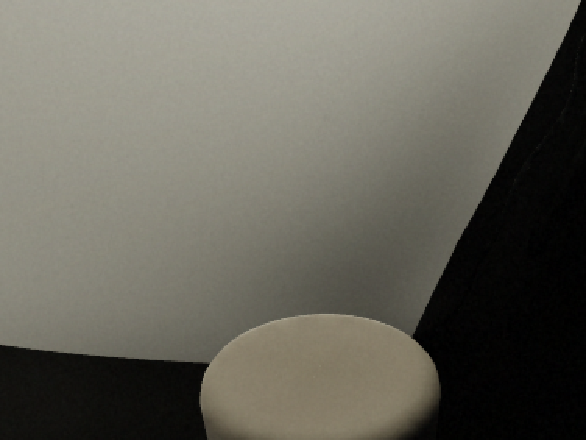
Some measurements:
depth diff the spot at pixel 161,365 - the spot at pixel 125,417 - 1.6 inches
farther of the spot at pixel 345,387 and the spot at pixel 544,198 - the spot at pixel 544,198
depth diff the spot at pixel 125,423 - the spot at pixel 250,431 - 7.0 inches
distance between the spot at pixel 544,198 and the spot at pixel 345,387 - 12.9 inches
distance from the spot at pixel 125,417 to the spot at pixel 250,431 - 8.6 inches
